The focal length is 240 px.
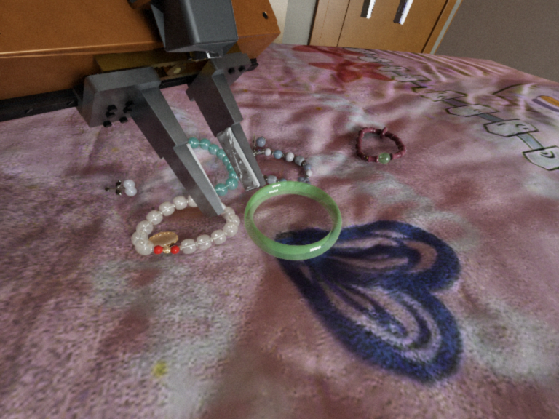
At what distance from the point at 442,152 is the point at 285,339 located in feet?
0.896

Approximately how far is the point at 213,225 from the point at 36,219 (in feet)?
0.374

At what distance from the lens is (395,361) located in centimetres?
12.0

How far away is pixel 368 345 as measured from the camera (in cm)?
12.4

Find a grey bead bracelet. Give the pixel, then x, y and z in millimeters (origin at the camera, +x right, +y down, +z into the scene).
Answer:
(279, 155), at (0, -54, 244)

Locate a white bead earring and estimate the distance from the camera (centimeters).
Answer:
(129, 184), 19.2 centimeters

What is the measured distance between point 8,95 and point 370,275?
197mm

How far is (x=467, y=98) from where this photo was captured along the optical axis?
0.411 meters

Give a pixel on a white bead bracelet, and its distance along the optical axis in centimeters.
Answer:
[159,239], 16.3 centimeters

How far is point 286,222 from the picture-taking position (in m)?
0.195

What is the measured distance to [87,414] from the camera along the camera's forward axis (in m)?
0.091

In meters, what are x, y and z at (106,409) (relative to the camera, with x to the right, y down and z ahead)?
(-0.066, 0.076, 0.093)

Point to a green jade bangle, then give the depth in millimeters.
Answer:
(330, 202), 199 millimeters

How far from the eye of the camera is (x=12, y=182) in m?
0.183

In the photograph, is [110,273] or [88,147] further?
[88,147]

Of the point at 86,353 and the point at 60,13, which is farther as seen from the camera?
the point at 86,353

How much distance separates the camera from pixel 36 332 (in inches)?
4.19

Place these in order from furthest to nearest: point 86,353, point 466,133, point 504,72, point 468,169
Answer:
point 504,72 > point 466,133 > point 468,169 > point 86,353

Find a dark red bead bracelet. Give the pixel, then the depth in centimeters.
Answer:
(402, 151), 25.7 centimeters

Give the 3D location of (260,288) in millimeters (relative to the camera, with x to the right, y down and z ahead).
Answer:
(-12, 50, 154)

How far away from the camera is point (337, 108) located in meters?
0.334

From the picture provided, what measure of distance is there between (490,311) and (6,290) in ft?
0.860
